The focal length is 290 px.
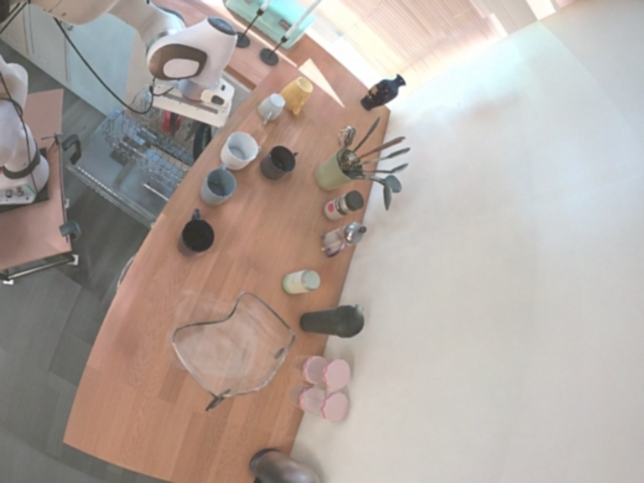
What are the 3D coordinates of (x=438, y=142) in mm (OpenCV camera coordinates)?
(466, -396, 1047)

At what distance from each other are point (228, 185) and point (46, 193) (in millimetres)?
597

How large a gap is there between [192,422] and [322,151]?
1.054 meters

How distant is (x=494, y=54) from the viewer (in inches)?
39.96

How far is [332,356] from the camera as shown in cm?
88.5

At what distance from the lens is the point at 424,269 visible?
0.787 meters

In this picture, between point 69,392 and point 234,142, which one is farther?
point 69,392

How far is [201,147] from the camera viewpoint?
0.981 metres

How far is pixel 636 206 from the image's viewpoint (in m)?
0.346

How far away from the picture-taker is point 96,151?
108.6 centimetres

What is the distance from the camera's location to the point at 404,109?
4.748 feet

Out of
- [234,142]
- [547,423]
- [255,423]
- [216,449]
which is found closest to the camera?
[547,423]

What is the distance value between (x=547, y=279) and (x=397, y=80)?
1.131 meters

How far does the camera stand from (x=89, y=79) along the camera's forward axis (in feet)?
3.544

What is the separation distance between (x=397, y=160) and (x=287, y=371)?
962 mm

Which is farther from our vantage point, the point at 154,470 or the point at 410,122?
the point at 410,122

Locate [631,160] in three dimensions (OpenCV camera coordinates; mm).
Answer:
(722, -189, 377)

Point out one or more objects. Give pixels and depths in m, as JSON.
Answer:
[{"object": "glass jar", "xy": [324, 407], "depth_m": 0.669}, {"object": "black mug", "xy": [285, 163], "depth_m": 0.966}, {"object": "white cup", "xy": [237, 154], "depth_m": 0.887}, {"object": "clear kitchenware", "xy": [252, 347], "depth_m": 0.713}, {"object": "dark container", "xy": [346, 325], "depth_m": 0.730}]
